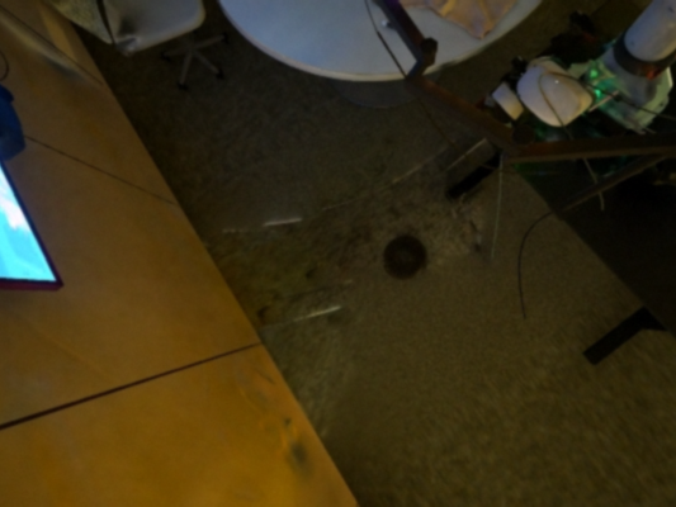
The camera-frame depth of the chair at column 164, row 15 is one hundred fifty-nine centimetres.
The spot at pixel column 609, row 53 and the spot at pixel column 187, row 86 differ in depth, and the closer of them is the spot at pixel column 609, row 53.
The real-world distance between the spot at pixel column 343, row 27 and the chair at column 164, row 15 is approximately one hundred centimetres.
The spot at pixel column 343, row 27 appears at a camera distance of one hundred fourteen centimetres.
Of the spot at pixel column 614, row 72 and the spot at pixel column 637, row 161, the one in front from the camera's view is the spot at pixel column 637, row 161.
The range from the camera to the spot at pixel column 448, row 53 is one hundred seven centimetres.
